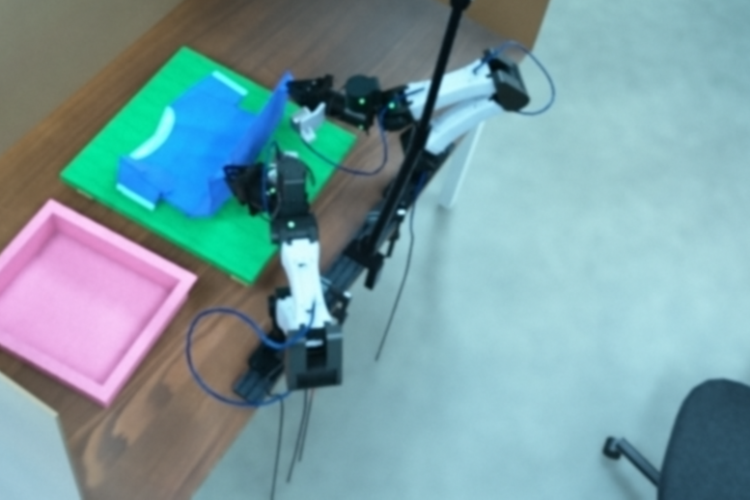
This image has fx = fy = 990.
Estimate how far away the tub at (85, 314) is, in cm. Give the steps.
Physical size ≈ 30.9 cm
Edges: (32, 367), (109, 230)
Size in pixels = √((109 − 32)² + (367 − 230)²) = 157 px
Distance = focal length × physical size ÷ size in pixels = 990 × 30.9 ÷ 157 = 194.8 cm
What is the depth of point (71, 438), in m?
1.847
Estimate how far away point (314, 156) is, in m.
2.235
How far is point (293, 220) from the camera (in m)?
1.794
